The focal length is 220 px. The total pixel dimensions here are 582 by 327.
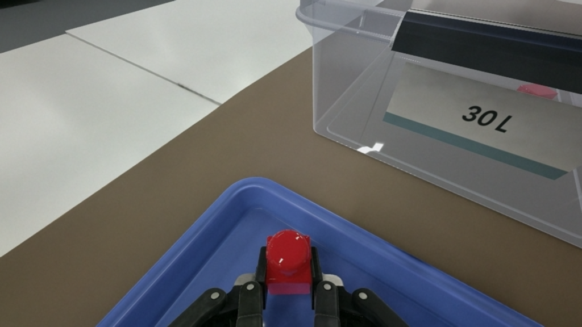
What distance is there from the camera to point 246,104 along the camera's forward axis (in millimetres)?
374

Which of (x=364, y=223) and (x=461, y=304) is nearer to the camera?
(x=461, y=304)

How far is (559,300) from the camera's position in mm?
193

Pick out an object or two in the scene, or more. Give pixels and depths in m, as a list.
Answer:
- red block (283,245): 0.137 m

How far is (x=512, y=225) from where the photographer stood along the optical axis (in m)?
0.24

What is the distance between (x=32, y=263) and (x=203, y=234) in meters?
0.18

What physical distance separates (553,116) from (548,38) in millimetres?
66

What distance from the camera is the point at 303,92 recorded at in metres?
0.40

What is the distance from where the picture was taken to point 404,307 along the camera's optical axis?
188 millimetres

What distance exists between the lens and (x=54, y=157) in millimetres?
312

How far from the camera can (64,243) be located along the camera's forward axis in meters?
0.23

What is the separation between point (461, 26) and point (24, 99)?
2.165 feet

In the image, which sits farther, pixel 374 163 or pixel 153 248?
pixel 374 163

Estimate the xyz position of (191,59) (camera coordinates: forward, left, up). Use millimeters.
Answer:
(491, 223, 235)

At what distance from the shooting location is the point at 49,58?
505 millimetres

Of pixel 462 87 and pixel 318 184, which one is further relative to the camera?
pixel 318 184

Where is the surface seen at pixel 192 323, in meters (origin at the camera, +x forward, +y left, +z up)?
(0.102, 0.046, -0.075)

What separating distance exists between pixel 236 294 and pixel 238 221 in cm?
11.7
